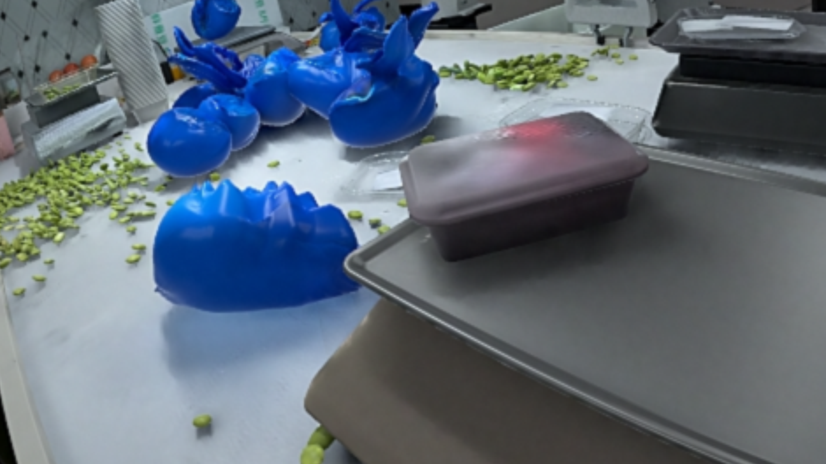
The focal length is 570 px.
End to end, the packed tub located at 461,188 spans about 148 mm.
Seen from the camera, the packed tub located at 461,188 lies at a depth of 321 mm.
